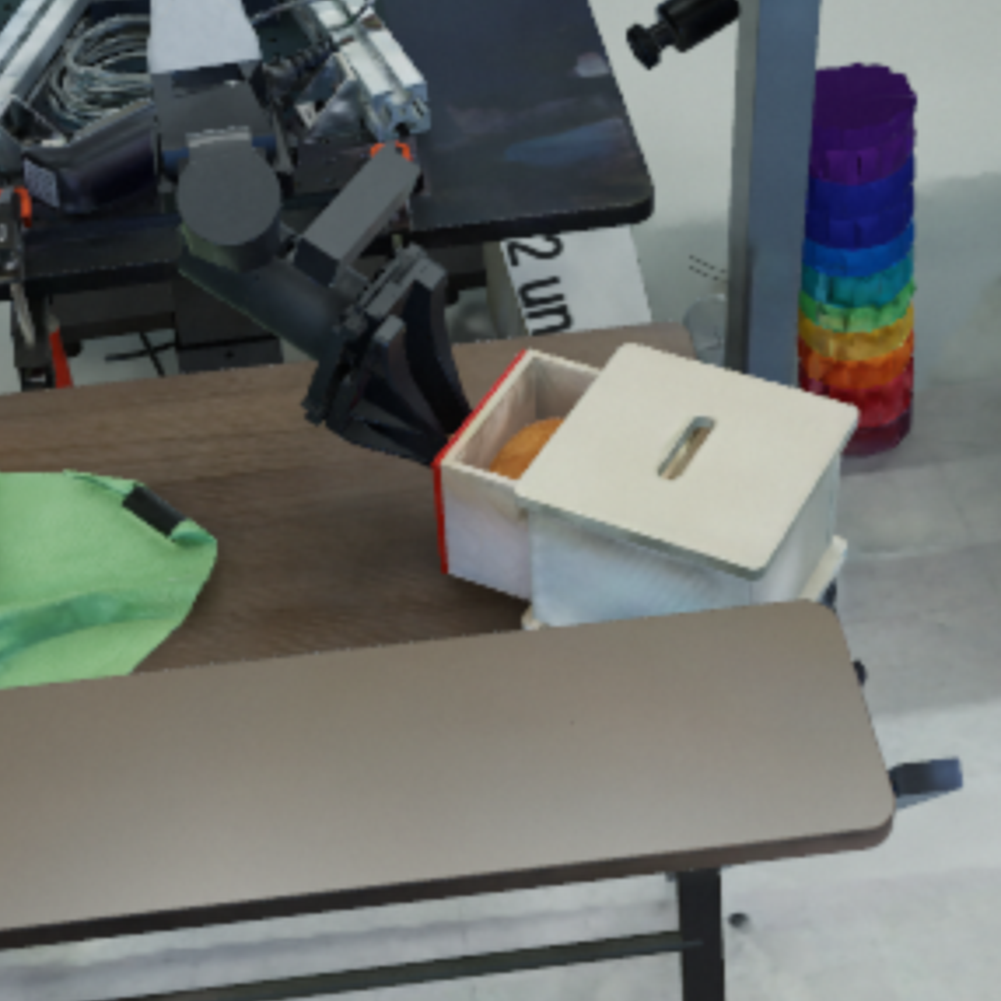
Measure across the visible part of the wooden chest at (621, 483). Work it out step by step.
Physical size ≈ 23.1 cm
Endpoints: (434, 496), (839, 468)
Size in pixels = √((839 - 434)² + (496 - 468)²) = 406 px
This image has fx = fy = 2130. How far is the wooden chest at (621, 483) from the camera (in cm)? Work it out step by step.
Distance from the camera = focal length · physical size / size in pixels = 2130 · 23.1 / 406 = 121.2 cm
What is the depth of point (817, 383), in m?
2.335
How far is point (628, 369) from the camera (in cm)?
124.5
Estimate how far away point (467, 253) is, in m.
2.574
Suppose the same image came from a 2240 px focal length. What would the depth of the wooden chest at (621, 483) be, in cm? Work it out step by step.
Distance from the camera = focal length · physical size / size in pixels = 2240 · 23.1 / 406 = 127.4 cm
